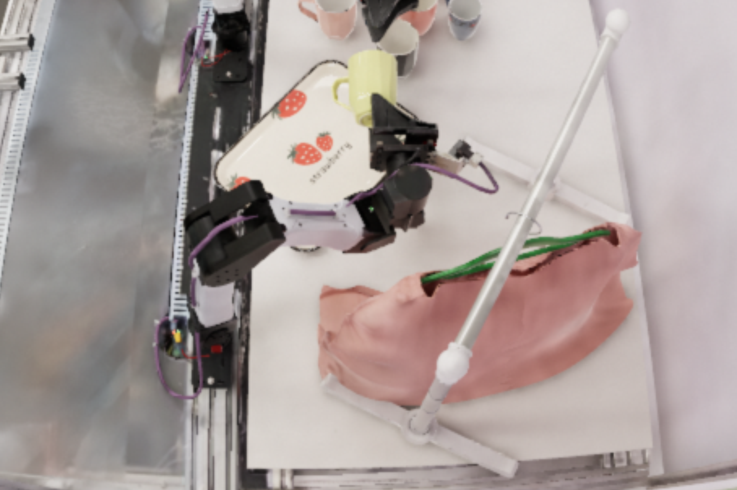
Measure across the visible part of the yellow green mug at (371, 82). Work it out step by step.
True size ≈ 11.8 cm
Edges: (345, 109), (395, 59)
Size in pixels = √((395 − 345)² + (109 − 59)²) = 71 px
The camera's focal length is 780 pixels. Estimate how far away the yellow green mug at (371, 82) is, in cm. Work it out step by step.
Distance from the camera = focal length × true size ÷ size in pixels = 780 × 11.8 ÷ 71 = 129.6 cm
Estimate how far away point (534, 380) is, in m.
1.287
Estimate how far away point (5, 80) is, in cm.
149.1
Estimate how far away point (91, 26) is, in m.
1.591
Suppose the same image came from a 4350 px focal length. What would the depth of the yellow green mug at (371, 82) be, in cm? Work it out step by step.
Distance from the camera = focal length × true size ÷ size in pixels = 4350 × 11.8 ÷ 71 = 723.0 cm
